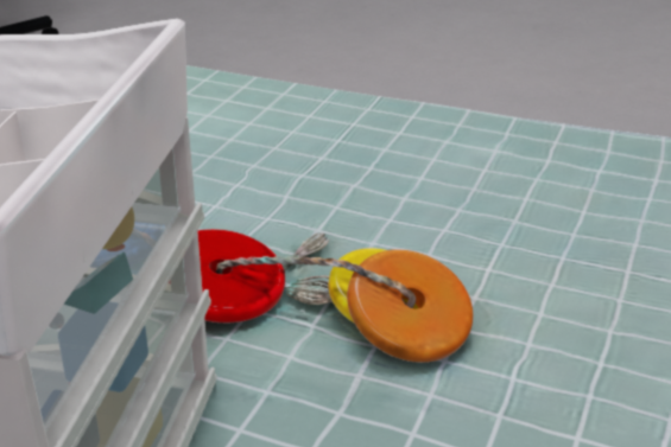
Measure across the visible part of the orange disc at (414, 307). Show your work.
True span ≈ 8.7 cm
Endpoints: (351, 276), (468, 335)
Span in pixels = sqrt((468 - 351)^2 + (335 - 276)^2) = 131 px
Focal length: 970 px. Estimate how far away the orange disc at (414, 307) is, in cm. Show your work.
Distance = focal length * true span / span in pixels = 970 * 8.7 / 131 = 64.4 cm
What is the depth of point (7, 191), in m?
0.39
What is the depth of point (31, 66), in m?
0.53
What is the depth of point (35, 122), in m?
0.44
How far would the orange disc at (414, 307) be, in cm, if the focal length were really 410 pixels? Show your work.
Distance = focal length * true span / span in pixels = 410 * 8.7 / 131 = 27.2 cm
